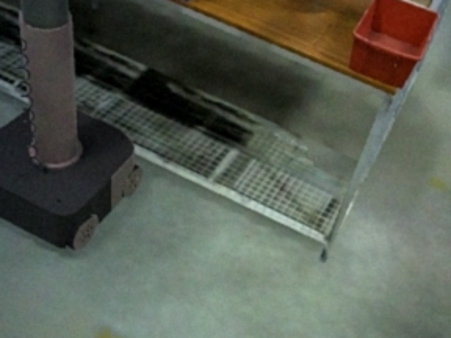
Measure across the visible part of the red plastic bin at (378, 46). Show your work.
Real size ≈ 22.1 cm
Edge pixels: (356, 26), (422, 53)
Size in the image = √((422 − 356)² + (53 − 26)²) = 71 px
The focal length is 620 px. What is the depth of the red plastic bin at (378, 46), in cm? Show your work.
Depth = focal length × real size ÷ size in the image = 620 × 22.1 ÷ 71 = 193.0 cm
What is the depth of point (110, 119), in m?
2.725
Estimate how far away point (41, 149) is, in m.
2.249
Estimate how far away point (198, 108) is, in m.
2.894
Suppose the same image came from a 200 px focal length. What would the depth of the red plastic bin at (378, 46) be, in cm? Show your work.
Depth = focal length × real size ÷ size in the image = 200 × 22.1 ÷ 71 = 62.3 cm
